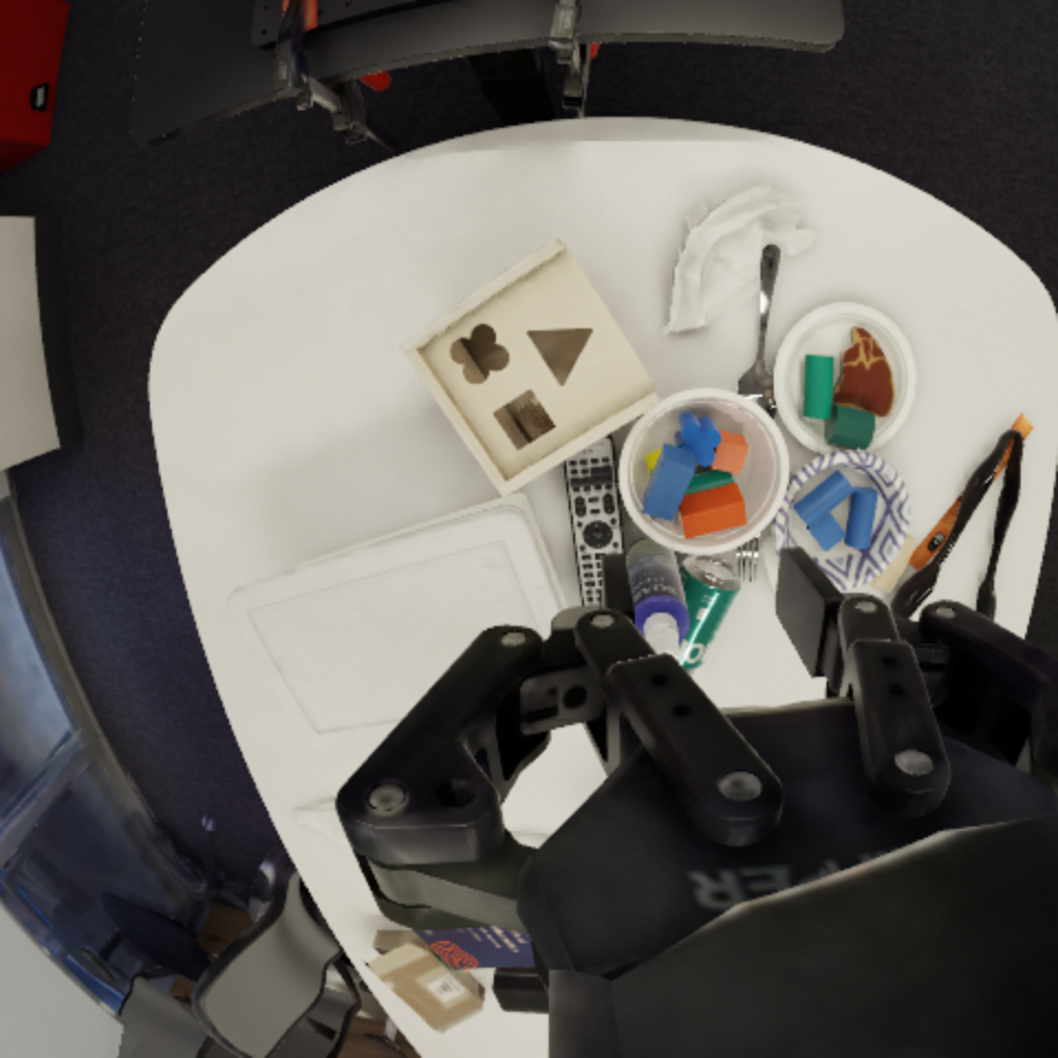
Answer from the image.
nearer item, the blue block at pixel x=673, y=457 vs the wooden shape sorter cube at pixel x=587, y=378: wooden shape sorter cube
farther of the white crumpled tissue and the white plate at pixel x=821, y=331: white plate
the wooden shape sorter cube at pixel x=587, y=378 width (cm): 14.1
